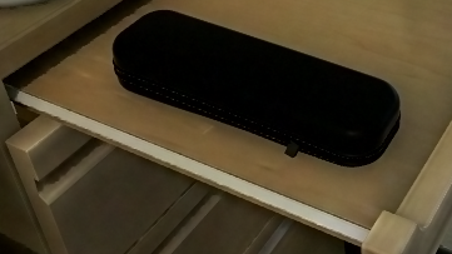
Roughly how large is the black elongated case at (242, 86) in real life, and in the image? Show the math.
Actual size ≈ 17.6 cm
Endpoints: (112, 43), (394, 137)
Apparent size = √((394 − 112)² + (137 − 43)²) = 297 px
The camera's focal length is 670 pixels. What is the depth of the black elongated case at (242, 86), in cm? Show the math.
Distance = focal length × actual size / apparent size = 670 × 17.6 / 297 = 39.7 cm
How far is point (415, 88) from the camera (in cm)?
41.1
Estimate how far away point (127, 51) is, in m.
0.400
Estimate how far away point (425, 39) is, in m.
0.454
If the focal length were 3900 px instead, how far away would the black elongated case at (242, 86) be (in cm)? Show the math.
Distance = focal length × actual size / apparent size = 3900 × 17.6 / 297 = 231.1 cm
